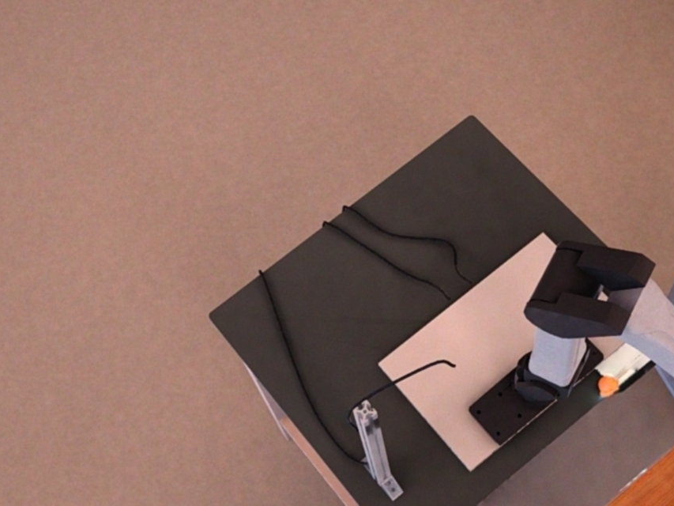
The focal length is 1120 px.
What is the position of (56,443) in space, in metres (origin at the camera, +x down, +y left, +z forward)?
(0.407, 0.600, 2.383)

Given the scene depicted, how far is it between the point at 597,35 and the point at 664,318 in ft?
5.276

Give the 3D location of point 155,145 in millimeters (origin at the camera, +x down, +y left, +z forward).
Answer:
(-254, 432, 2653)

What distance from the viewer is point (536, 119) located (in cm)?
258.5

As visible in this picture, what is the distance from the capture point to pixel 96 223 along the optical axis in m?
2.585

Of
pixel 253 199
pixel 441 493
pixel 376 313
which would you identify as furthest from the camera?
pixel 253 199

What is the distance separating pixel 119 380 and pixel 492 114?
104.1cm

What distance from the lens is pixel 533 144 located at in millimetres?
2561

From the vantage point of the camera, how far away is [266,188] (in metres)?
2.580

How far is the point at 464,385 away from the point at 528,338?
0.382 ft

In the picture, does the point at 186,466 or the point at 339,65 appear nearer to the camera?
the point at 186,466

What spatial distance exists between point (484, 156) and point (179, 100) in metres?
1.137

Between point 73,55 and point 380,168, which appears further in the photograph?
point 73,55

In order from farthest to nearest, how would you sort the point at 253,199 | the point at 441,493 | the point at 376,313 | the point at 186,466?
the point at 253,199 → the point at 186,466 → the point at 376,313 → the point at 441,493

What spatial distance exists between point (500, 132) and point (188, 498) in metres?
1.074

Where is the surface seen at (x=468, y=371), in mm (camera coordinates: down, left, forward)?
(170, -190, 1616)

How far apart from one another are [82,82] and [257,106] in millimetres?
449

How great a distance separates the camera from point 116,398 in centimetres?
241.0

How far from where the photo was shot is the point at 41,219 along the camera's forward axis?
2.603m

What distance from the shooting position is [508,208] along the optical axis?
5.652ft

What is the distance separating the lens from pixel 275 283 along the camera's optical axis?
1709mm

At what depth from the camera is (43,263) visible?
2556mm

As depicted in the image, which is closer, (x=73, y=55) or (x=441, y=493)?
(x=441, y=493)
